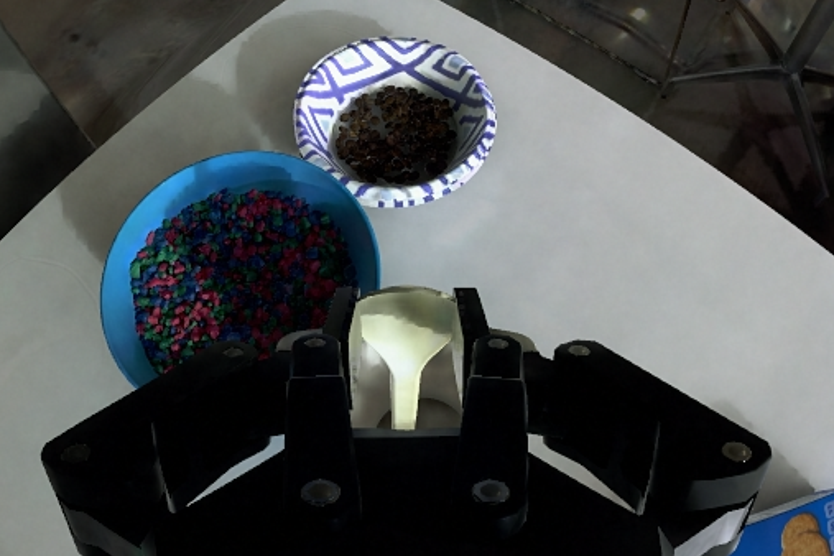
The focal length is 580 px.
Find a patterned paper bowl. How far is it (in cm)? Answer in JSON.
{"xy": [351, 76], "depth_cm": 45.5}
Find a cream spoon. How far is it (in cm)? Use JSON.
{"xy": [400, 318], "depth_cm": 18.7}
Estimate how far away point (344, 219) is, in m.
0.362
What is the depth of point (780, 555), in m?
0.250
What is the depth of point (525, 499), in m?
0.076
